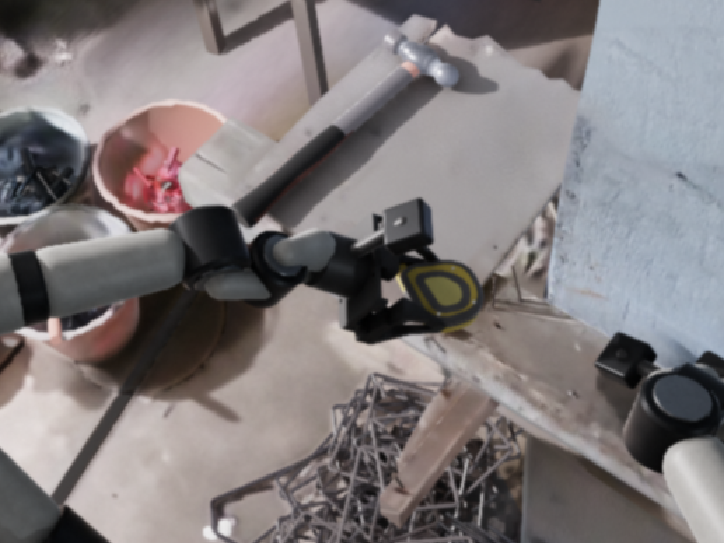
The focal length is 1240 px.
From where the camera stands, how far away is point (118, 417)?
240.1cm

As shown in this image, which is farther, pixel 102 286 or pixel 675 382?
pixel 102 286

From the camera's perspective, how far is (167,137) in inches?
101.93

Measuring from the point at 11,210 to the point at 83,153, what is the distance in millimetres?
188

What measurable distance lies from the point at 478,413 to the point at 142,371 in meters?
1.21

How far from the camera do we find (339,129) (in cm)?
146.4

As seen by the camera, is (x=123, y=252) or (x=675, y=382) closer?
(x=675, y=382)

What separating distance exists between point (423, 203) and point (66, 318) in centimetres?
144.7

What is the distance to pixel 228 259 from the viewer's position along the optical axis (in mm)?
1074

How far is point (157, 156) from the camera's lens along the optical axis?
8.577 feet

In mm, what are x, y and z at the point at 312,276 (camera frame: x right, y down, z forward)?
(-46, 5, 1169)

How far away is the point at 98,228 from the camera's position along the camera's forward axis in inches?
96.23

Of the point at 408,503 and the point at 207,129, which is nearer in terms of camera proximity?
the point at 408,503

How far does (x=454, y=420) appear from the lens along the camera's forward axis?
4.514ft

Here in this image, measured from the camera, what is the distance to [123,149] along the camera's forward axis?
2.54 metres

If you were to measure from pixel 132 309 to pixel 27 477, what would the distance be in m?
1.38

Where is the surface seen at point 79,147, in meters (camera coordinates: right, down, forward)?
(-0.586, -0.257, 2.567)
